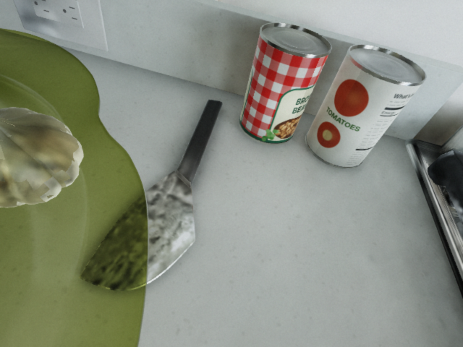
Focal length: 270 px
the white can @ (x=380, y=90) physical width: 6.9 cm.
